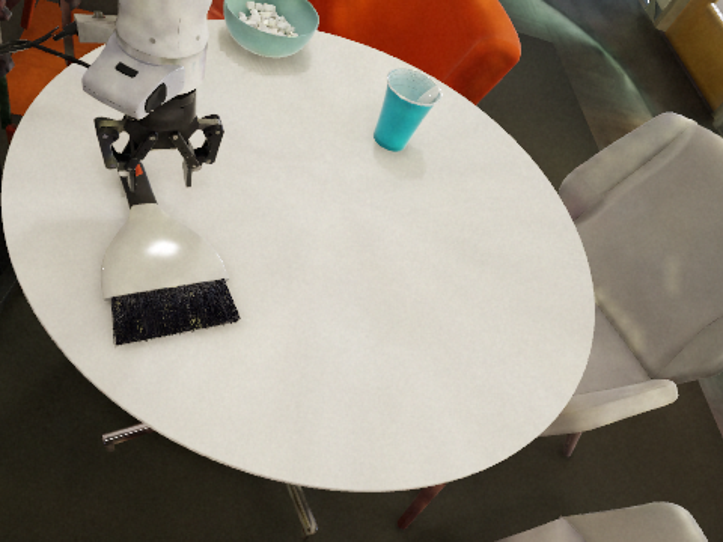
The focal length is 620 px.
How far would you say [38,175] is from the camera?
80.6cm

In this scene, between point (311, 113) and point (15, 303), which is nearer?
point (311, 113)

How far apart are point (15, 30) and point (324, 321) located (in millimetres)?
1843

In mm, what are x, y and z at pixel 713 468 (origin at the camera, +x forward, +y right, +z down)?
(1870, 1075, 606)

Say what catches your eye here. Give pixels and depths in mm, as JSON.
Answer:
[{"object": "teal bowl", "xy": [306, 29], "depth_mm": 1162}, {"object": "blue cup", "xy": [404, 122], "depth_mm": 1019}]

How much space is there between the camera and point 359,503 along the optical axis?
1.452 metres

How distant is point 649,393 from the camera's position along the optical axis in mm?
1126

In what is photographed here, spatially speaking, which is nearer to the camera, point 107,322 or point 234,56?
point 107,322

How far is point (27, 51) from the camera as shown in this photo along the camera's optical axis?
6.534 ft

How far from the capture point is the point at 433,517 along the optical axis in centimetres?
149.0

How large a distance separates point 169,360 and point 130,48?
0.337 metres

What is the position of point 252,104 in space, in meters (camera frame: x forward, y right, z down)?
(1.030, -0.182, -0.278)

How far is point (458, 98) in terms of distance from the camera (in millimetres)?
1251

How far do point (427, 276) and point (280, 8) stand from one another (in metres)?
0.624

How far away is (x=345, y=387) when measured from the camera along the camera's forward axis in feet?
2.505

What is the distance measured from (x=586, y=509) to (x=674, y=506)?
70.0 cm

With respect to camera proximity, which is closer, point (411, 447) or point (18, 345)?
point (411, 447)

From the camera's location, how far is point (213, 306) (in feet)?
2.484
